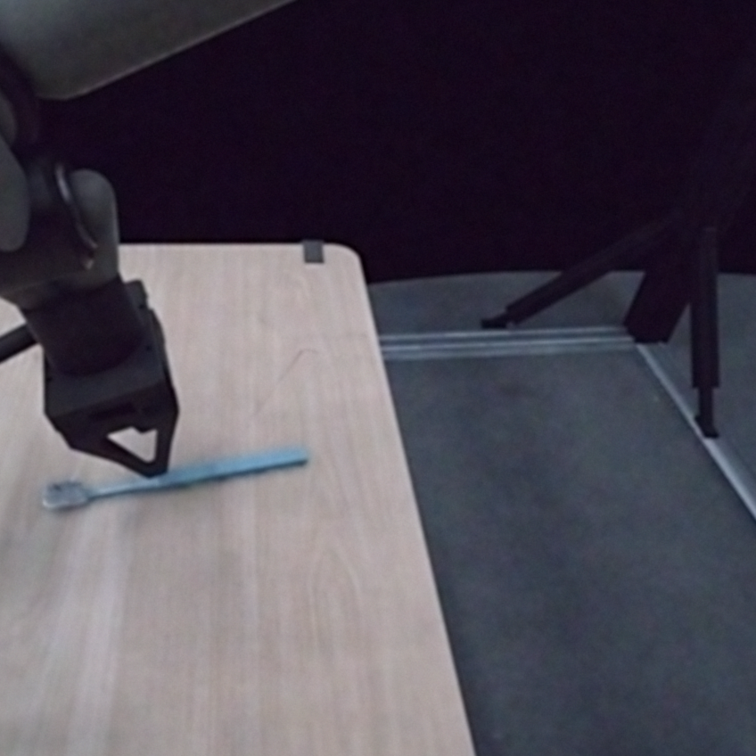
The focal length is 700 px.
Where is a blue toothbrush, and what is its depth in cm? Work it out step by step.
Pixel: (66, 497)
Endpoints: (42, 497), (306, 453)
Span in the image = sqrt((306 - 42)^2 + (497 - 453)^2) = 268 px
Real span ≈ 18.2 cm
Distance = focal length * real span / span in the image = 700 * 18.2 / 268 = 47.5 cm
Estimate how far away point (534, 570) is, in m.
1.187
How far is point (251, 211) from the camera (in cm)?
152.9
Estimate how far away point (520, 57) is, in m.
1.406
